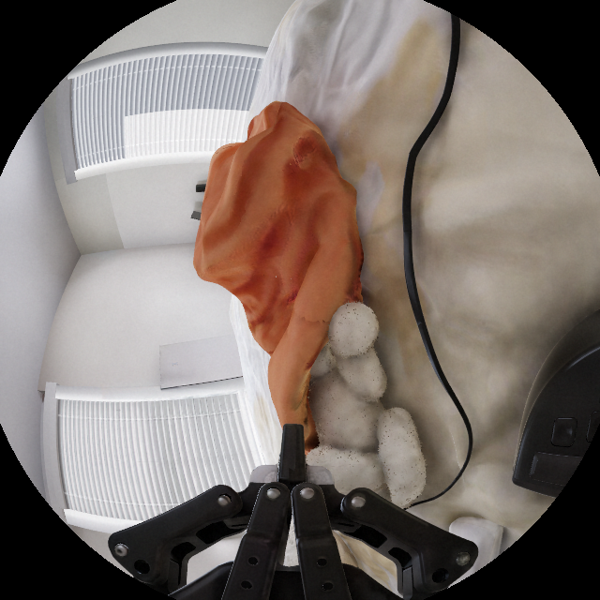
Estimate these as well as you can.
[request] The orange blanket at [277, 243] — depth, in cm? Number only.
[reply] 19.6
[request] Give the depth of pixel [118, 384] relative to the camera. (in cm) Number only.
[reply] 112.2
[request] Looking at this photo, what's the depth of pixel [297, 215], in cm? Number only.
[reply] 17.8
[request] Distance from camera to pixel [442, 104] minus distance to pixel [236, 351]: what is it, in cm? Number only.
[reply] -138.6
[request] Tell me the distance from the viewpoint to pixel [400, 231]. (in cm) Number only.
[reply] 11.9
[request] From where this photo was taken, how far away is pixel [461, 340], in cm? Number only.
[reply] 10.1
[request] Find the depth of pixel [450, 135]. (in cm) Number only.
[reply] 8.3
